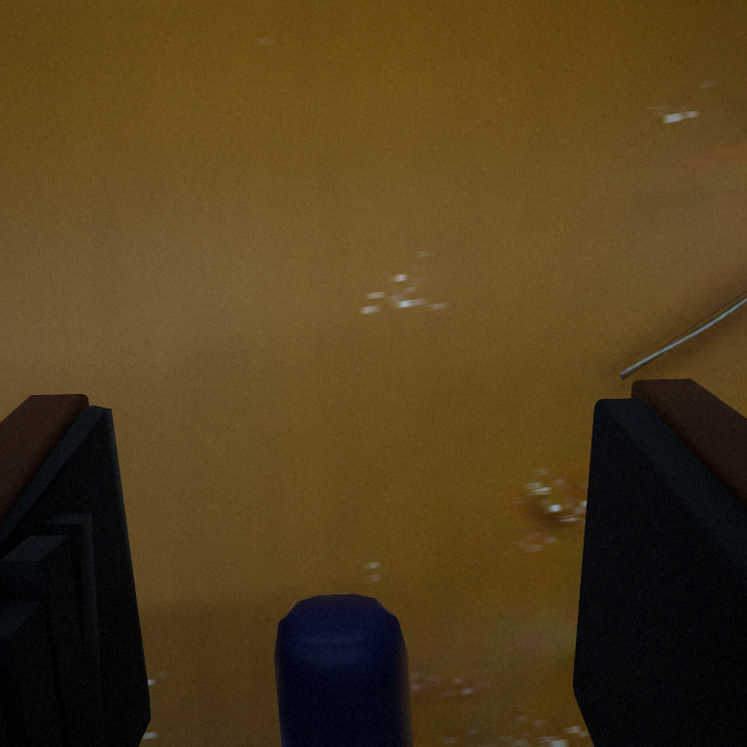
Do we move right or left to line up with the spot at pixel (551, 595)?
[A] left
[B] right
[B]
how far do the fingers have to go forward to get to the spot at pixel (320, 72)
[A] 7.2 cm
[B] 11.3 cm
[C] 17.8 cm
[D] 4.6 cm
[B]
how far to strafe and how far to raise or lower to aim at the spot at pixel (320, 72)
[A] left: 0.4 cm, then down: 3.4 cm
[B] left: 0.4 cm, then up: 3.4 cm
[B]
